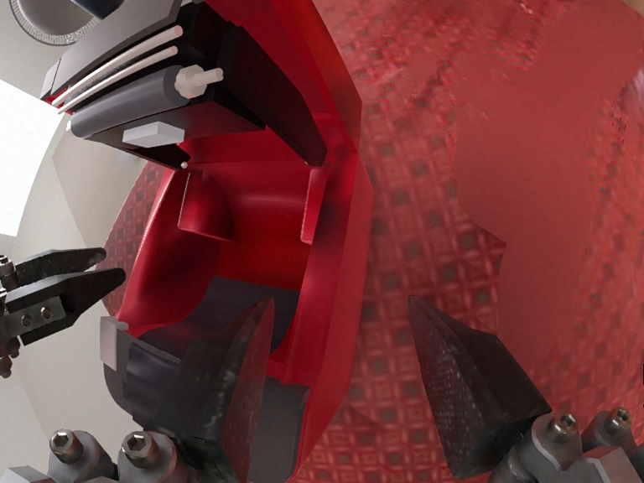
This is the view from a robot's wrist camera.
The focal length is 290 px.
**Question:** depth of the point at x=252, y=69
Use mm.
**Answer:** ~61 mm.

**Question:** depth of the point at x=251, y=288
Use mm.
**Answer:** ~154 mm.

**Question:** depth of the point at x=83, y=300
Use mm.
**Answer:** ~92 mm.

**Question:** depth of the point at x=90, y=266
Use mm.
**Answer:** ~131 mm.

